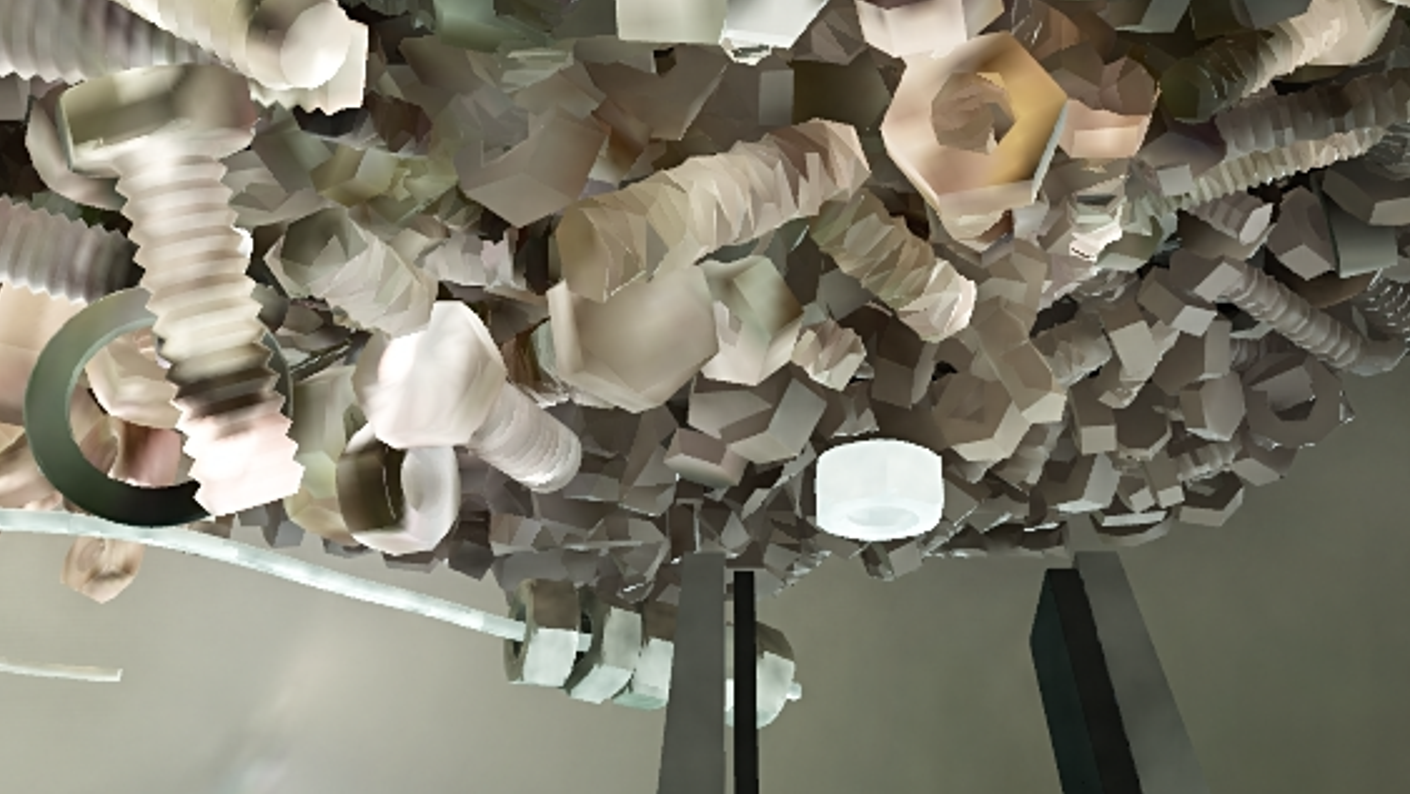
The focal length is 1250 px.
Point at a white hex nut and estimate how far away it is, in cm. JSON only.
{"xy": [882, 477], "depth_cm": 13.0}
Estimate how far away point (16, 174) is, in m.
0.123
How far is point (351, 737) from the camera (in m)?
0.235
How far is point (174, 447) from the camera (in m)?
0.150
